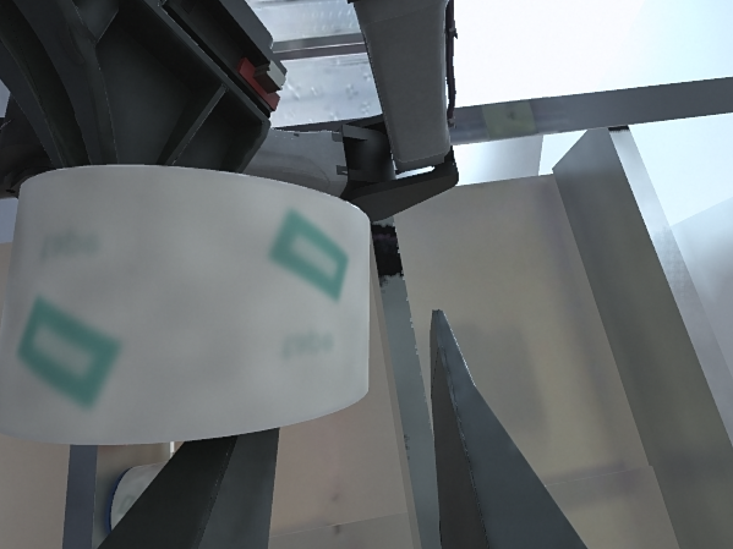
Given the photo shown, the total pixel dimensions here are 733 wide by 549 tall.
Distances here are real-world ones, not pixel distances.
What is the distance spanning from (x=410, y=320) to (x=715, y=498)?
47.0 centimetres

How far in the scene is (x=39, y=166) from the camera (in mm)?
265

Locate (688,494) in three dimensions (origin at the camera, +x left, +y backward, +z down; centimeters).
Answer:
(-46.7, -55.0, 31.7)

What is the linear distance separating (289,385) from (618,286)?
69.5 centimetres

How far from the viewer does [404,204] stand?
0.390 meters

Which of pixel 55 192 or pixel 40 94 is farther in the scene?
pixel 40 94

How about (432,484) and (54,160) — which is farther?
(432,484)

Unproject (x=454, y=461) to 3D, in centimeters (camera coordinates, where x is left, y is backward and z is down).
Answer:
(-2.1, -8.9, 4.3)

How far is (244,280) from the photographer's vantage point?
2.95 inches

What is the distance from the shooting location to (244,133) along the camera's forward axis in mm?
153

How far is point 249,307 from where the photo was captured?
0.075 m

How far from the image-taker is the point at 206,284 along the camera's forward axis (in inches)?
2.84

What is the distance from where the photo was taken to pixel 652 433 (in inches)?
23.58

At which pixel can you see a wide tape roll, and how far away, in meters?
(114, 265), 0.070 meters

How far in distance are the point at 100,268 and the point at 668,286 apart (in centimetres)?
65.4

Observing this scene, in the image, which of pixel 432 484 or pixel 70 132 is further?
pixel 432 484

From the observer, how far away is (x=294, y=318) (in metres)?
0.080

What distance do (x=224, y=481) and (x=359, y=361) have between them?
3.9 cm
